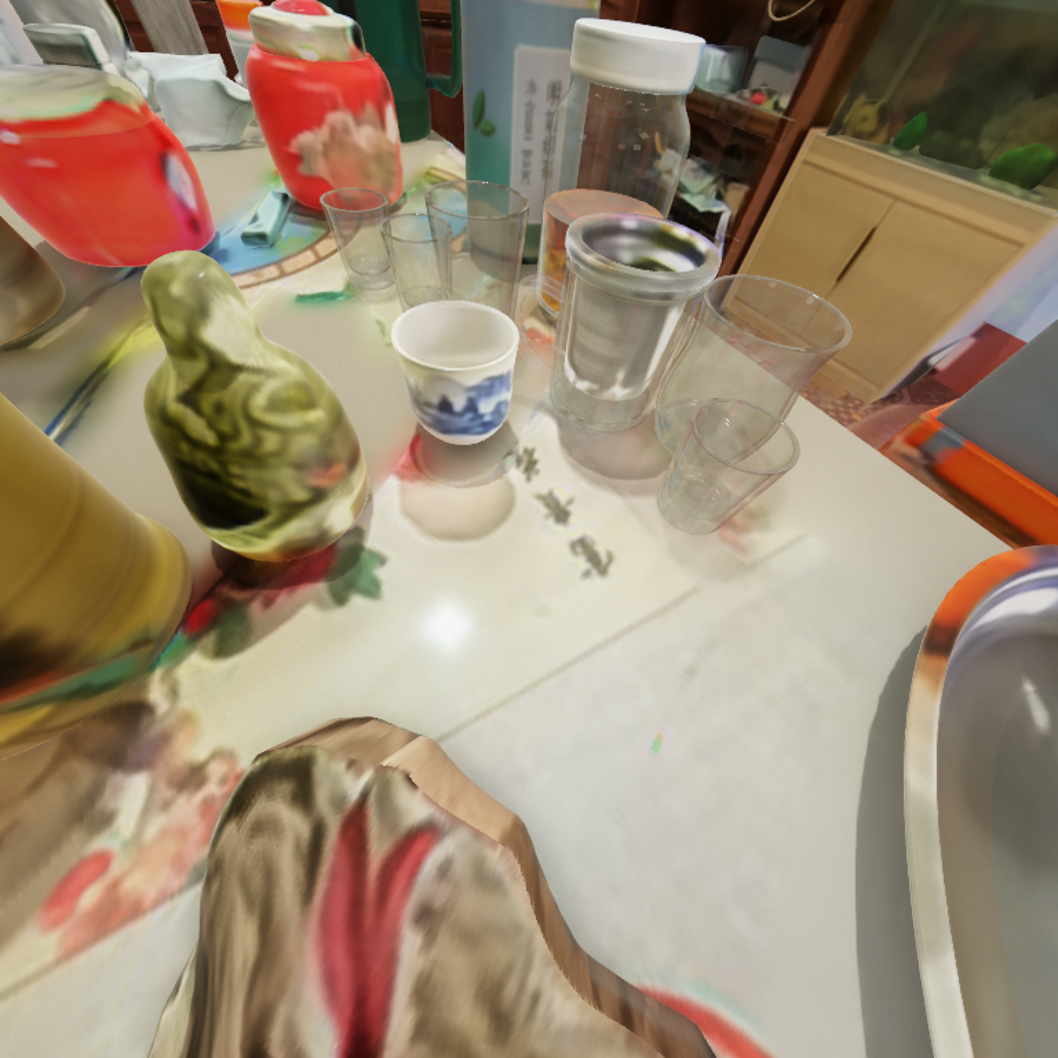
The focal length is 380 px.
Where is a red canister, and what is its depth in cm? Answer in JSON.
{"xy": [86, 219], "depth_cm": 26.6}
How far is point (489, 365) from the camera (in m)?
0.175
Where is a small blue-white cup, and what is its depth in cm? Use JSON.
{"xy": [478, 338], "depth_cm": 21.6}
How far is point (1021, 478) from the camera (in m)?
0.234
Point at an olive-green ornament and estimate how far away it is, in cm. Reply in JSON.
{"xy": [221, 397], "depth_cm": 12.5}
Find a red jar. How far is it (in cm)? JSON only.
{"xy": [346, 117], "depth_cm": 33.7}
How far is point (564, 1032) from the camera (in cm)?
8.9
